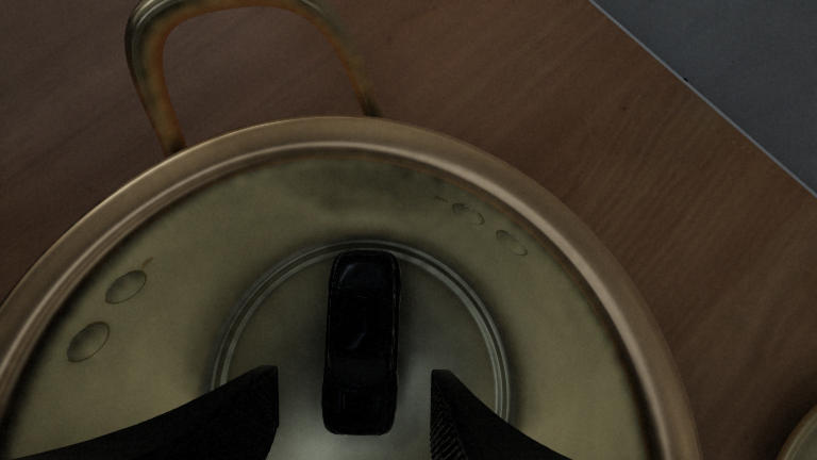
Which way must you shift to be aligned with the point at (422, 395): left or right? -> right
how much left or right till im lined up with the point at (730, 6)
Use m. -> 0.148 m to the right
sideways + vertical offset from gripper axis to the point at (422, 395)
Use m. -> 0.023 m to the right, 0.018 m down
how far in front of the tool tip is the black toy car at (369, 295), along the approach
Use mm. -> 14 mm
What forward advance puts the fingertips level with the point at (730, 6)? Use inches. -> 1.6 in
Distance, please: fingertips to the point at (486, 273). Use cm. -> 6.2 cm
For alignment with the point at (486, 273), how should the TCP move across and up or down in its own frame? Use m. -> 0.047 m to the right, 0.032 m up
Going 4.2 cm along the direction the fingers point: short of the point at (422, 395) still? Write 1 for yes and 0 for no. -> 0
